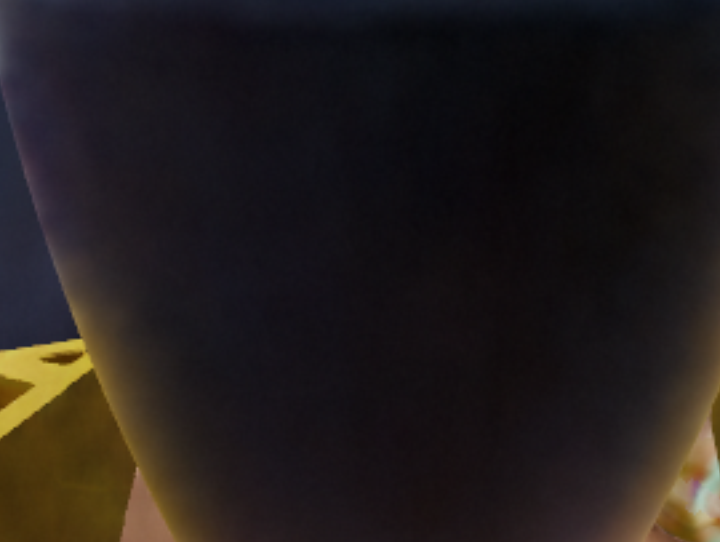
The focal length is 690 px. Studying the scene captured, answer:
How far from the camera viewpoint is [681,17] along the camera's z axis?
0.02 m

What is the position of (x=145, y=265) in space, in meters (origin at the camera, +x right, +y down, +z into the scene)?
(-0.011, 0.000, 0.034)

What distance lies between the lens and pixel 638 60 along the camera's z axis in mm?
23

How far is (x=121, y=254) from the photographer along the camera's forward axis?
0.03 meters

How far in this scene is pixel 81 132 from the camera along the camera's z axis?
0.03 meters

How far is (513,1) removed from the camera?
22 mm

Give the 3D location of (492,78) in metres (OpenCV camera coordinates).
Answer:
(0.005, -0.007, 0.023)

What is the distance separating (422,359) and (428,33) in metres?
0.02

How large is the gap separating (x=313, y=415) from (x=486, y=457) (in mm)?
10

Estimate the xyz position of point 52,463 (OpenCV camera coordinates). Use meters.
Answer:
(-0.037, 0.025, 0.077)

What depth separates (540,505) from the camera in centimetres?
4.3

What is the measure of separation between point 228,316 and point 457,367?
11 millimetres

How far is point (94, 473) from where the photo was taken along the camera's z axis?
0.09 meters

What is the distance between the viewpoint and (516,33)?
2.2 centimetres

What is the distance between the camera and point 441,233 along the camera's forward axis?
2.8 cm
